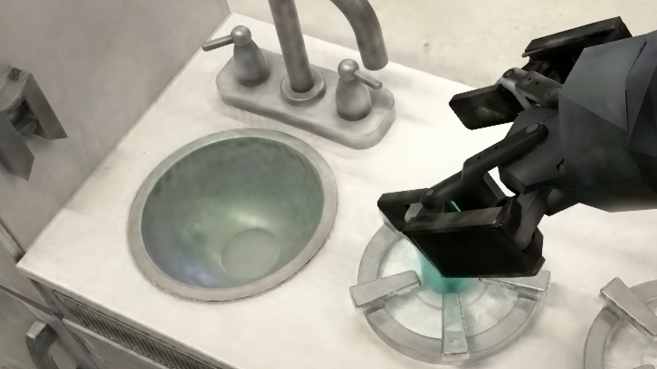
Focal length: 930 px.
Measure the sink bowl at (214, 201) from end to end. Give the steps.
Actual span ≈ 16.3 cm
Edge pixels: (136, 262), (329, 166)
Apparent span = √((329 − 136)² + (262 − 166)²) = 216 px
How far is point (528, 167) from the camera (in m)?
0.40
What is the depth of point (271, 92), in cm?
77.4
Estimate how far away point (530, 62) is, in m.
0.48
